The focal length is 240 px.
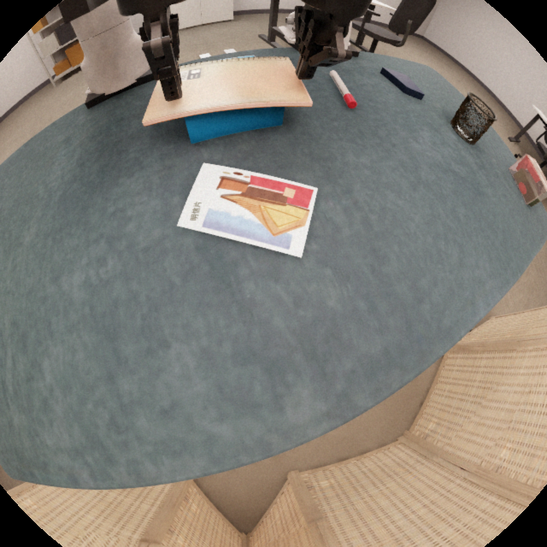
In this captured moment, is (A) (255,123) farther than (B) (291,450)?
No

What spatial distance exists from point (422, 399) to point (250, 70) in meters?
1.363

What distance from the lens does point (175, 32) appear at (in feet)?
0.438

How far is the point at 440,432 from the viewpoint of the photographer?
0.652 m

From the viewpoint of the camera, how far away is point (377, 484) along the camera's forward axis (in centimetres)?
55.5

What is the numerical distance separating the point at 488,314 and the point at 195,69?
1767 millimetres

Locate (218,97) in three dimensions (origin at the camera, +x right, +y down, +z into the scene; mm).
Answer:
(-69, -219, 235)

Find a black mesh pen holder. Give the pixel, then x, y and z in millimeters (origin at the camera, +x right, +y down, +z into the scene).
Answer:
[457,118], at (419, -353, 342)

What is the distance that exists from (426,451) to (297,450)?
1.824 ft

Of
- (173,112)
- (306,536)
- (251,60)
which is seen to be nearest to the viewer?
(173,112)

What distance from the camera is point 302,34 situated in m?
0.176

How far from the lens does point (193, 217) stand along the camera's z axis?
25.2cm

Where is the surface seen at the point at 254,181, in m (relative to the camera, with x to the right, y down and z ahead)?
(-0.023, -0.110, 0.270)

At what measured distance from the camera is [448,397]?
0.745 meters

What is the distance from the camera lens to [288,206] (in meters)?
0.264

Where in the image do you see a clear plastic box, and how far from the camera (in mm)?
[518,172], 341 mm

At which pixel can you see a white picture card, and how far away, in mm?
(239, 196), 263 mm

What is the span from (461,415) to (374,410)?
40.0 cm

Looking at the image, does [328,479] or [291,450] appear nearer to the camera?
[328,479]

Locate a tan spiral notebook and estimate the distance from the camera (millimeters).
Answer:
[232, 74], 254 millimeters

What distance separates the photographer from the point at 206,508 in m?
0.624
